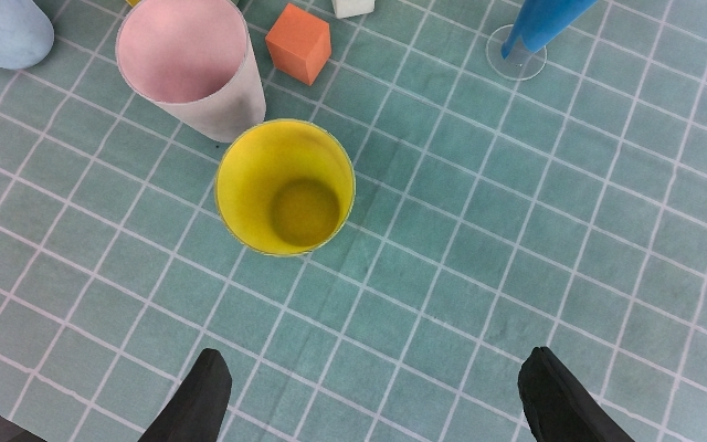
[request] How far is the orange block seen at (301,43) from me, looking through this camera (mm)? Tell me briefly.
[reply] 249 mm from the camera.
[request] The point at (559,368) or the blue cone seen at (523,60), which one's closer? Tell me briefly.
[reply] Pretty sure it's the point at (559,368).
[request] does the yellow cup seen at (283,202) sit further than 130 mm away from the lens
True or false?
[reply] true
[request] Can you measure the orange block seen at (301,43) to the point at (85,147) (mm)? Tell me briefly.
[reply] Roughly 191 mm.
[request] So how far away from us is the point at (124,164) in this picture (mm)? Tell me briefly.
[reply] About 270 mm from the camera.
